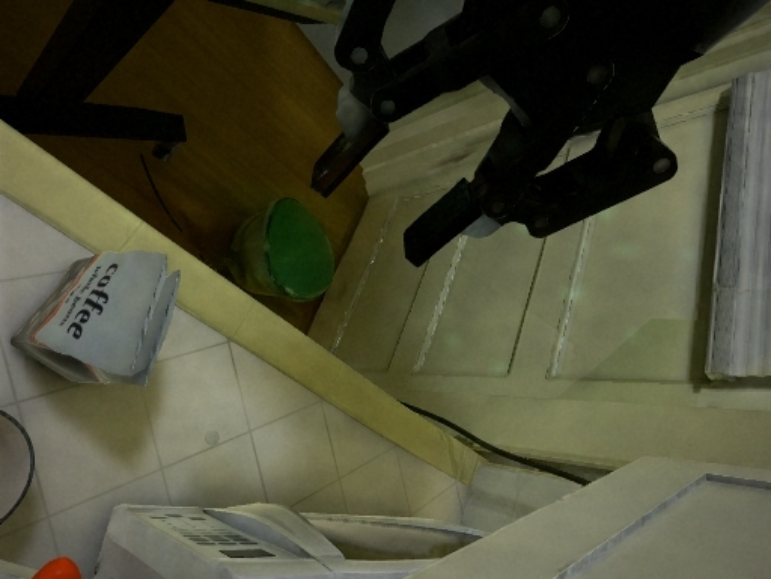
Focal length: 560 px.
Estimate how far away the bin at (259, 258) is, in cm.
166.9
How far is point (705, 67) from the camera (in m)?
1.25
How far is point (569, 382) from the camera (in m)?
1.07
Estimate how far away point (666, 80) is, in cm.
19.1
